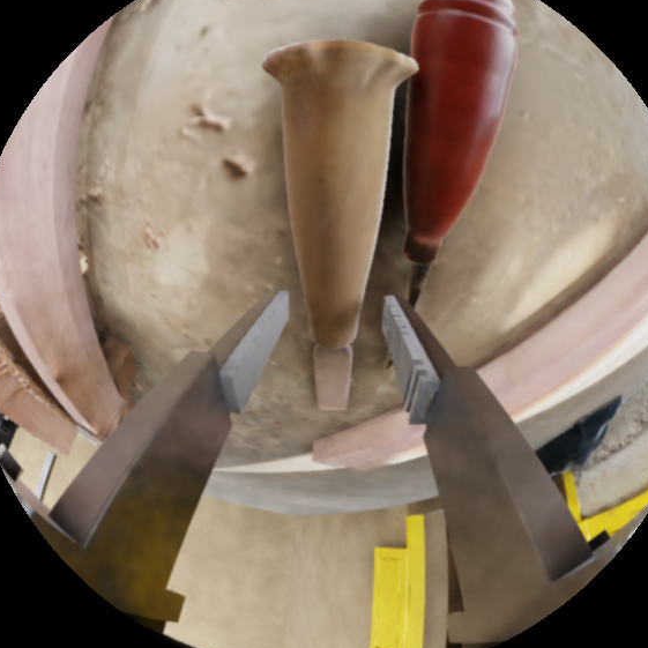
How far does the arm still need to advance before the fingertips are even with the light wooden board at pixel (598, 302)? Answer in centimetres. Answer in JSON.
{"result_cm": 0.7}
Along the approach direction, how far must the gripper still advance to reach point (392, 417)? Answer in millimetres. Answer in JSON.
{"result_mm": 65}
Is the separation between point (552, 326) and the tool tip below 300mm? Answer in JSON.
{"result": true}
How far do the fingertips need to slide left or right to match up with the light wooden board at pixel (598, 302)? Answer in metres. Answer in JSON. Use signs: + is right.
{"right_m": 0.162}
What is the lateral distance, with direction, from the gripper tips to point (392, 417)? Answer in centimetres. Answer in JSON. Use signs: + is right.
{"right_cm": 4.5}
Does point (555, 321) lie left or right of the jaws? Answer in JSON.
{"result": "right"}
